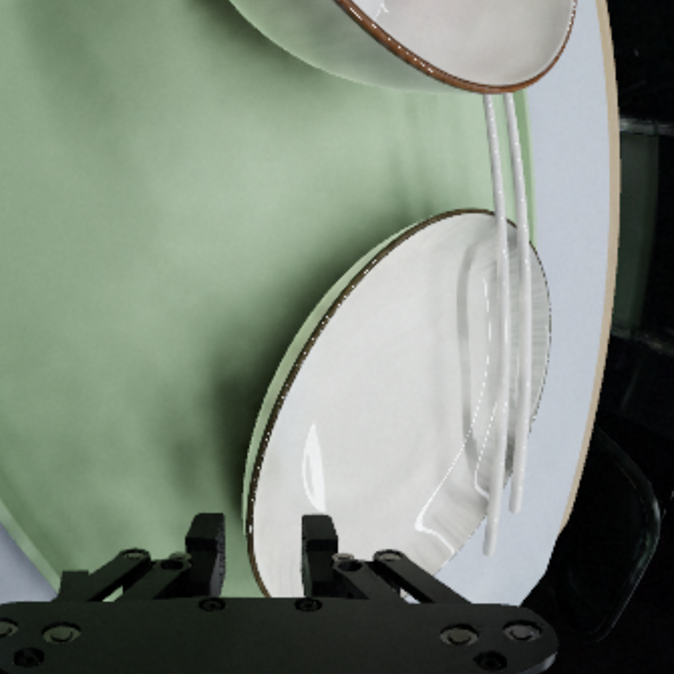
For this image, determine the depth of the white chopstick near (503, 260). Answer in centimeters. Number only. Answer: 17.6
what depth is the spot at pixel (57, 401) at
Answer in centimeters. Number only. Answer: 11.7
How far apart are the spot at pixel (391, 499) and the white chopstick near (503, 260) in real space, point to point in centimeters? Number only. Answer: 12.1
Tell me the distance from the viewpoint to the spot at pixel (377, 238). Answer in centimeters. Number only. Answer: 18.1
Estimate how far from the lens the spot at pixel (624, 477) is. Answer in centimeters. Number only. Answer: 62.4
